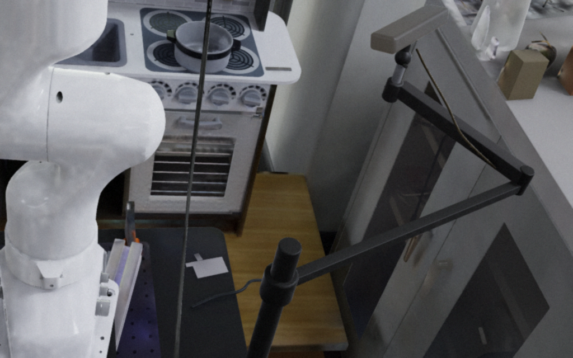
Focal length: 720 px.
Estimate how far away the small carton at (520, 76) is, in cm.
133.7
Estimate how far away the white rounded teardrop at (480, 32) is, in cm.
140.7
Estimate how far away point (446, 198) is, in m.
1.54
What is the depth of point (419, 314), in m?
1.64
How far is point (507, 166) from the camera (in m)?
1.10
